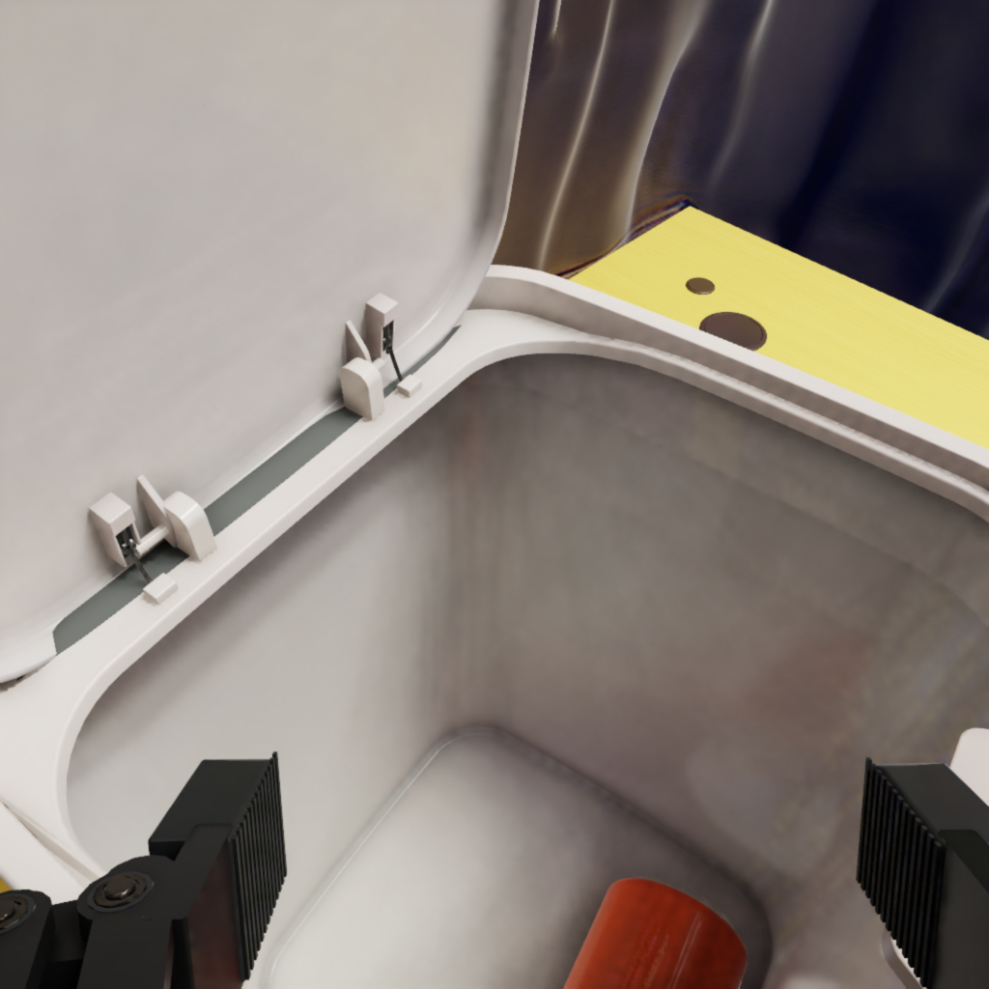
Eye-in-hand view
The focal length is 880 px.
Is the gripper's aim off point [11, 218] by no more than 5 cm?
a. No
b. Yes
a. No
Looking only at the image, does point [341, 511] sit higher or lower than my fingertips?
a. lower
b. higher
b. higher
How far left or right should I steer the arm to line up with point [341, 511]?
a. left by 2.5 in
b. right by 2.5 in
a. left by 2.5 in
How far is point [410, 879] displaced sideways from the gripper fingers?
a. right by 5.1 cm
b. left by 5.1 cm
b. left by 5.1 cm
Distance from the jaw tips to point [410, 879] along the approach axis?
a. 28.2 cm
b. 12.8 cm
a. 28.2 cm
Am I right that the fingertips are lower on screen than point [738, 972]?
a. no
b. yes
a. no
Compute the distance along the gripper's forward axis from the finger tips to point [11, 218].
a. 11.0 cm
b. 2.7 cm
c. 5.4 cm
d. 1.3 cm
c. 5.4 cm
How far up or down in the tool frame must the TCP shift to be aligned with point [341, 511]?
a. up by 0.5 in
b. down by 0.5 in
b. down by 0.5 in
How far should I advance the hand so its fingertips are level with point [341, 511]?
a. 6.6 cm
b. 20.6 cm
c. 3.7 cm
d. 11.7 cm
b. 20.6 cm
